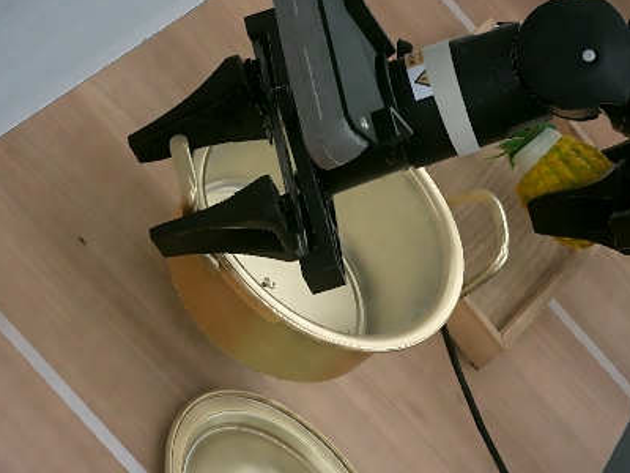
- What's the depth to the spot at x=51, y=364?
- about 183 cm
- Looking at this photo, what's the depth of the spot at x=197, y=434?
- about 188 cm
- In this picture, how far from the camera is the spot at x=93, y=237?
- about 192 cm
- i need the depth for the spot at x=208, y=431
- about 189 cm
- What's the z-distance of the spot at x=583, y=273 from the camera?
- about 227 cm
